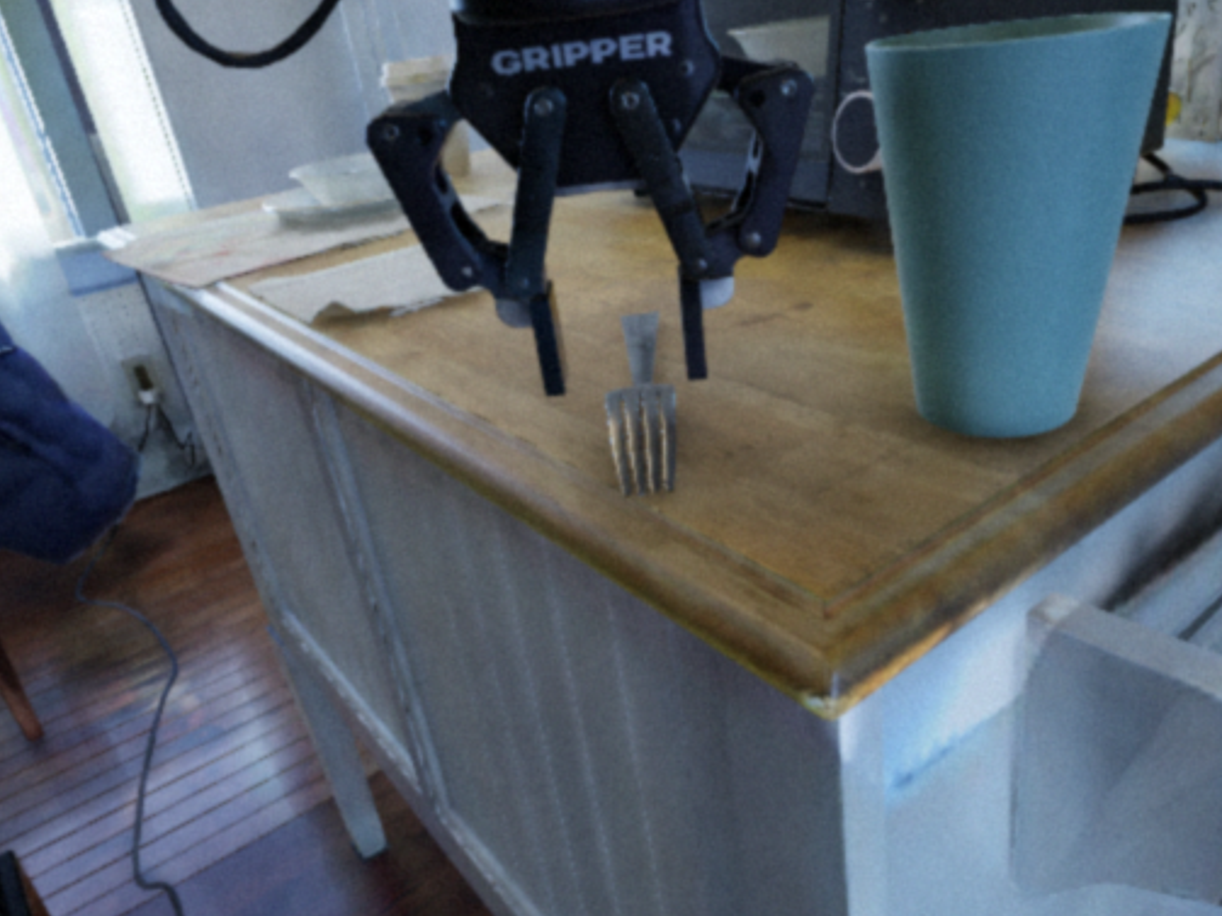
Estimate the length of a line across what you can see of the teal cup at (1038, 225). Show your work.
Physical size ≈ 14.3 cm
Opposite edges: (1016, 19), (1061, 424)
Size in the image = √((1061 − 1016)² + (424 − 19)²) = 407 px
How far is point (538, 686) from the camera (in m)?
0.519
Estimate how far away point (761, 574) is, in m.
0.271
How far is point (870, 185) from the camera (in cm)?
53.6
